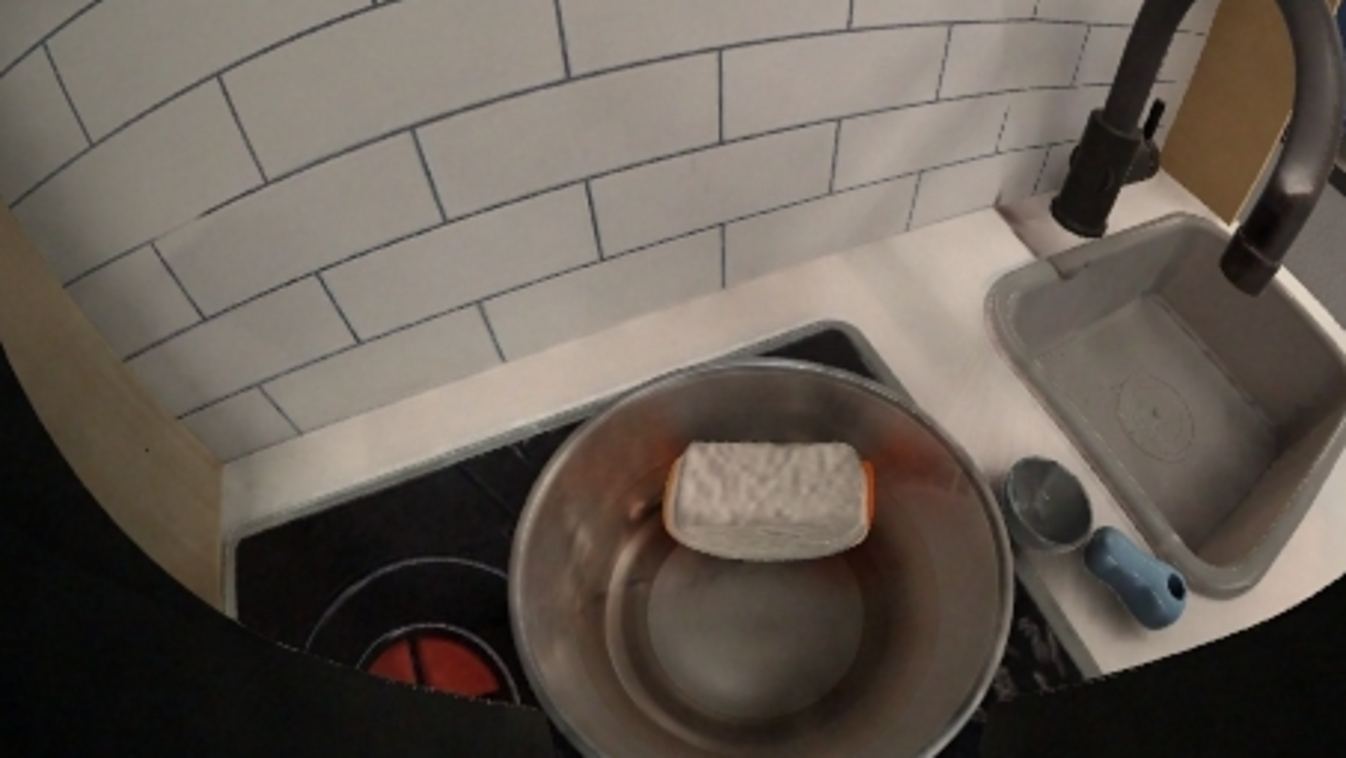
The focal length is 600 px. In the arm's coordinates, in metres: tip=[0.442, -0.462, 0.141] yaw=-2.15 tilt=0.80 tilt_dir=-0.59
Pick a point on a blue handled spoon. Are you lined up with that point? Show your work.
Blue handled spoon: at (1026, 500)
Going straight down, the gripper lands at: (754, 752)
Offset right in the picture ~ 0.100 m
Offset up in the picture ~ 0.079 m
Picture right, in the arm's axes = (cos(yaw), sin(yaw)) = (cos(-2.15), sin(-2.15)) = (-0.547, -0.837)
Picture up, in the arm's axes = (-sin(yaw), cos(yaw)) = (0.837, -0.547)
Move = offset right * picture right + offset up * picture up = 0.100 * (-0.547, -0.837) + 0.079 * (0.837, -0.547) = (0.011, -0.127) m
Target = tip + move = (0.442, -0.462) + (0.011, -0.127) = (0.453, -0.589) m
Length of the move = sqrt(0.011**2 + (-0.127)**2) = 0.127 m
Lined up (within 0.02 m)? 0.127 >= 0.02, so no
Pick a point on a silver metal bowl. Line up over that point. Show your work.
Silver metal bowl: at (907, 670)
Going straight down, the gripper lands at: (754, 752)
Offset right in the picture ~ 0.044 m
Offset up in the picture ~ 0.022 m
Picture right, in the arm's axes = (cos(yaw), sin(yaw)) = (cos(-2.15), sin(-2.15)) = (-0.547, -0.837)
Picture up, in the arm's axes = (-sin(yaw), cos(yaw)) = (0.837, -0.547)
Move = offset right * picture right + offset up * picture up = 0.044 * (-0.547, -0.837) + 0.022 * (0.837, -0.547) = (-0.006, -0.049) m
Target = tip + move = (0.442, -0.462) + (-0.006, -0.049) = (0.436, -0.511) m
Length of the move = sqrt((-0.006)**2 + (-0.049)**2) = 0.049 m
Lined up already (within 0.02 m)? 0.049 >= 0.02, so no
